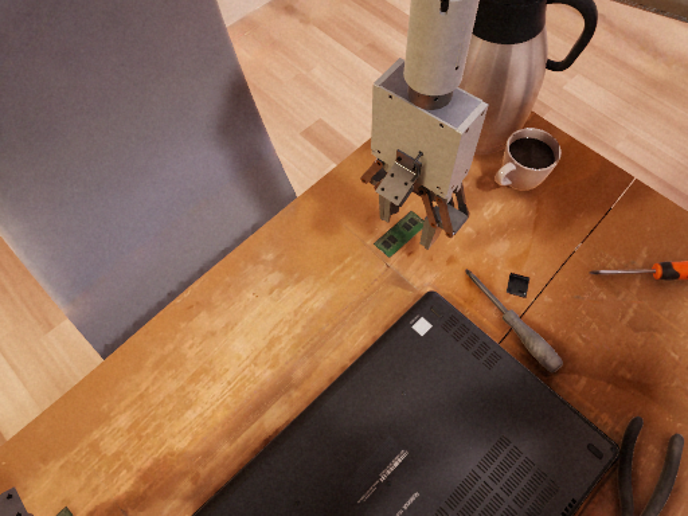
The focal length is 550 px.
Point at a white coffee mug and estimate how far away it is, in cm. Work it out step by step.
Location: (538, 152)
Edge pixels: (519, 189), (540, 130)
Span in pixels = √((540 - 519)² + (189 - 130)²) = 63 px
Actual span ≈ 7.7 cm
Distance from the camera = focal length × actual span / span in pixels = 550 × 7.7 / 63 = 67.2 cm
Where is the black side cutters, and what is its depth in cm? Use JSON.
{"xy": [632, 425], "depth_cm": 56.5}
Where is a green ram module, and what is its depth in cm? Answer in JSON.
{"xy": [384, 243], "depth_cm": 68.3}
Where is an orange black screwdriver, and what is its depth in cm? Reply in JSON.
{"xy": [671, 274], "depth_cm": 64.1}
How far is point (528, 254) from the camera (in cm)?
67.6
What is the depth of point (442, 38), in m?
0.381
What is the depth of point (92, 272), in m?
0.785
